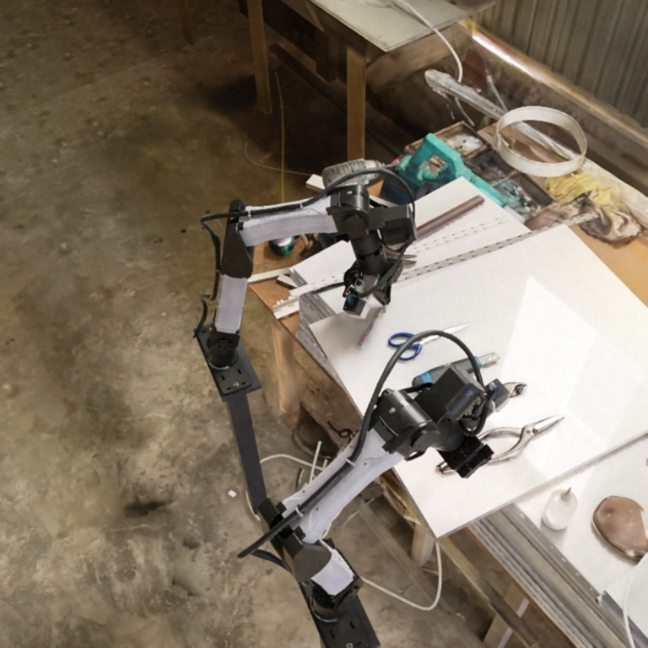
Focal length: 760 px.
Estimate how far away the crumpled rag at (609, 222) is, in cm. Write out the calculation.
Real span ~ 9.1 cm
Opposite edges: (609, 206), (610, 239)
Span in pixels = sqrt((610 - 609)**2 + (239 - 206)**2) = 33 px
Depth = focal length * real span / span in pixels = 760 * 9.1 / 33 = 209.6 cm
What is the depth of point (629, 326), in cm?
153.6
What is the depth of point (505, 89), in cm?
290.6
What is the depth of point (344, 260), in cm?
169.4
